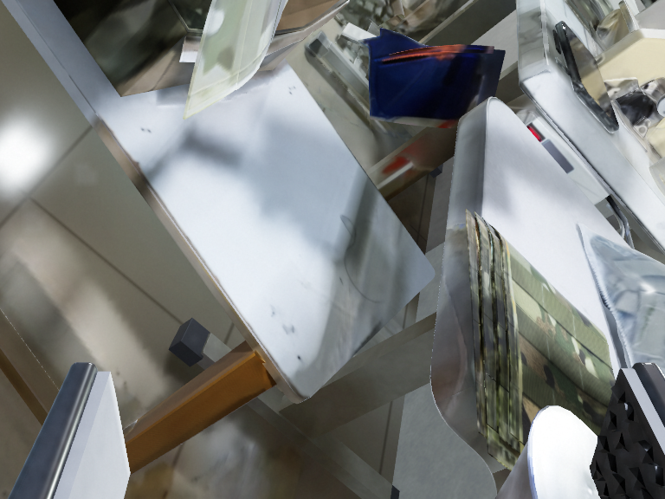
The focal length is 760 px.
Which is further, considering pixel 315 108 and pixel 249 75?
pixel 315 108

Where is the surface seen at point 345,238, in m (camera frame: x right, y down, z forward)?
(0.016, -0.013, 0.899)

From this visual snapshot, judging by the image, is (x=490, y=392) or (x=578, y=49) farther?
(x=578, y=49)

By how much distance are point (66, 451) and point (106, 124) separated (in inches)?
24.61

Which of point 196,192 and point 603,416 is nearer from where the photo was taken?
point 603,416

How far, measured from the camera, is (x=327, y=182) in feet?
3.062

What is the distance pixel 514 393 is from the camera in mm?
449

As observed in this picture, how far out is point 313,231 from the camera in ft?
2.807

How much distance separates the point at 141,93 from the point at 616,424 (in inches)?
27.31

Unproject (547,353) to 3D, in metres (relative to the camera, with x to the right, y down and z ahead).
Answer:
(0.143, 0.069, 0.508)

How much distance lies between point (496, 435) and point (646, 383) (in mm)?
323

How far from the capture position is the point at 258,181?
0.825 m

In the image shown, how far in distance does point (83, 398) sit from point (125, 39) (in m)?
0.634

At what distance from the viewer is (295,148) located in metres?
0.917

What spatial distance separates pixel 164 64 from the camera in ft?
2.296

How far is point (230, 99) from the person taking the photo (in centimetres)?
86.6

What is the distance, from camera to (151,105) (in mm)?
754
